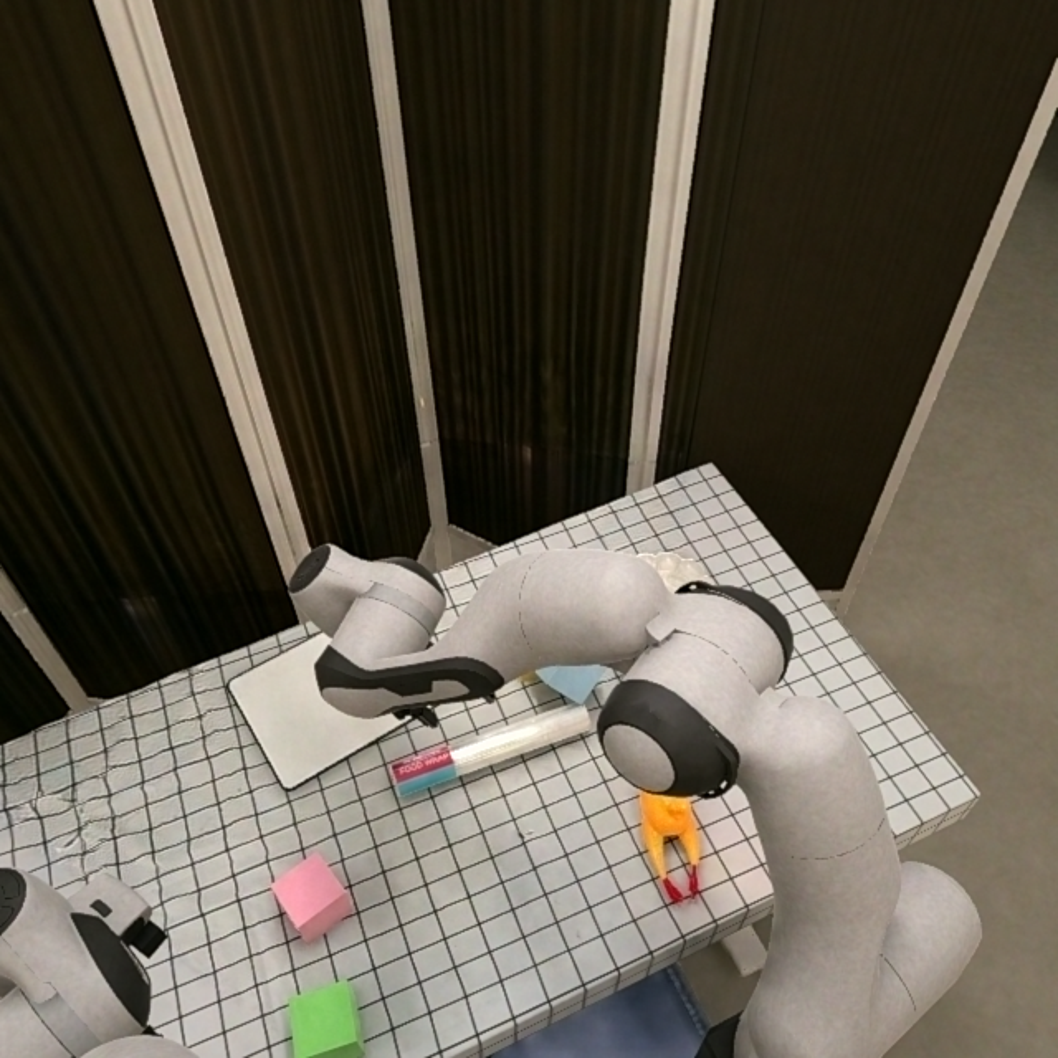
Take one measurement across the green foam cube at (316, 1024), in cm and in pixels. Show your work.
True size ≈ 7.8 cm
Edge pixels: (291, 1029), (358, 1017)
Size in pixels = √((358 - 291)² + (1029 - 1017)²) = 68 px
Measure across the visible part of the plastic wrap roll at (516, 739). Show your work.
True size ≈ 29.8 cm
Edge pixels: (393, 781), (588, 715)
Size in pixels = √((588 - 393)² + (781 - 715)²) = 206 px
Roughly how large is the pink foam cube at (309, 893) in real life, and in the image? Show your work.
True size ≈ 9.2 cm
Edge pixels: (291, 869), (332, 925)
Size in pixels = √((332 - 291)² + (925 - 869)²) = 69 px
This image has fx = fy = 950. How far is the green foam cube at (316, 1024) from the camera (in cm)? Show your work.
Distance = focal length × true size / size in pixels = 950 × 7.8 / 68 = 109.0 cm
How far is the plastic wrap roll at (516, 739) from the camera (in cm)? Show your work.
Distance = focal length × true size / size in pixels = 950 × 29.8 / 206 = 137.4 cm
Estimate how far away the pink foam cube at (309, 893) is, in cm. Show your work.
Distance = focal length × true size / size in pixels = 950 × 9.2 / 69 = 126.7 cm
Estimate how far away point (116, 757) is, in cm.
142.0
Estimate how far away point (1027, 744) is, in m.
2.23
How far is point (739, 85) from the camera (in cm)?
133.1
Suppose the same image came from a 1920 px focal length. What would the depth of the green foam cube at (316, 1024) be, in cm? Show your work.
Distance = focal length × true size / size in pixels = 1920 × 7.8 / 68 = 220.2 cm
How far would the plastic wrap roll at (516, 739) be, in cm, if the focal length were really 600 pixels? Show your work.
Distance = focal length × true size / size in pixels = 600 × 29.8 / 206 = 86.8 cm
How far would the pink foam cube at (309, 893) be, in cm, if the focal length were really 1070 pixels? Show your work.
Distance = focal length × true size / size in pixels = 1070 × 9.2 / 69 = 142.7 cm
